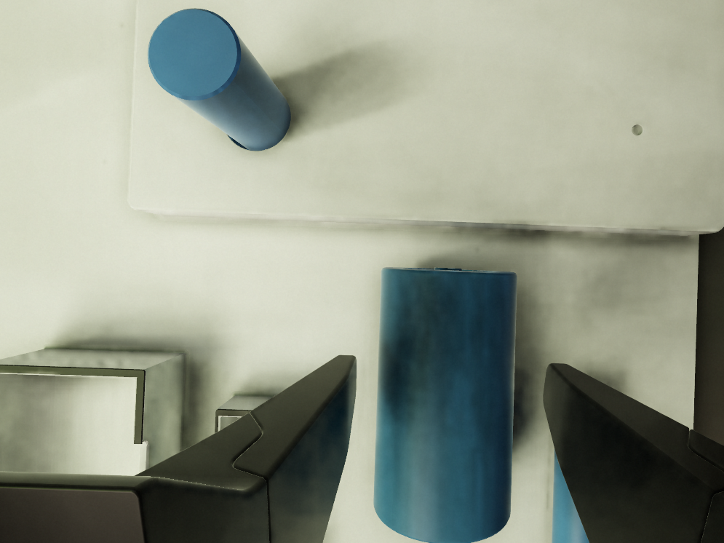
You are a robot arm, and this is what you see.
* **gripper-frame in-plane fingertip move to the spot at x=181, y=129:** Left by 6.6 cm / up by 5.6 cm.
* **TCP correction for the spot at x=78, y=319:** Left by 10.1 cm / up by 0.5 cm.
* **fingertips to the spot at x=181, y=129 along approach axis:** 2.4 cm.
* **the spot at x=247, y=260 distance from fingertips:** 6.5 cm.
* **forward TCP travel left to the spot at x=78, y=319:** 2.4 cm.
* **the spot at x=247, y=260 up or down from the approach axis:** Up.
